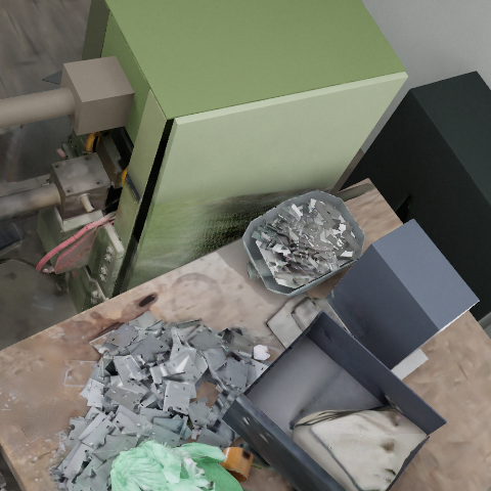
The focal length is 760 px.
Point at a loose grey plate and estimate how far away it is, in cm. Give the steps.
Position in the image: (146, 350)
Opposite edges: (141, 358), (160, 340)
Apparent size = sqrt((160 - 141)^2 + (358 - 340)^2) = 26 px
Real size ≈ 6.0 cm
Distance = focal length * real size / apparent size = 760 * 6.0 / 26 = 175.4 cm
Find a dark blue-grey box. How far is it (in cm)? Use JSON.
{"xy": [320, 361], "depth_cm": 182.9}
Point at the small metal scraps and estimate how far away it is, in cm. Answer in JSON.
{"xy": [326, 235], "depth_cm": 198.8}
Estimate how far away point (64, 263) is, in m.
1.98
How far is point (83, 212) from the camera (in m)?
1.85
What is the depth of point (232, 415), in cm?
165.4
